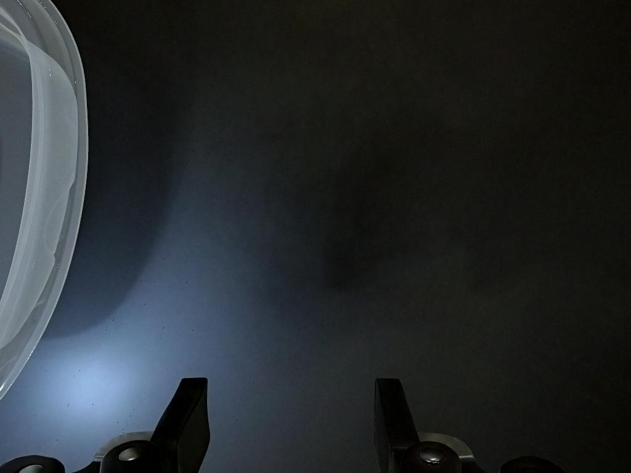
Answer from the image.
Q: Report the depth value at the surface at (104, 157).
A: 8.7 inches
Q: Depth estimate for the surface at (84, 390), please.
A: 9.2 inches
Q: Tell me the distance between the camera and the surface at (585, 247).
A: 8.6 inches
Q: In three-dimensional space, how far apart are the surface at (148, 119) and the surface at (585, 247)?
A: 7.5 inches
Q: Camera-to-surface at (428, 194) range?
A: 8.6 inches
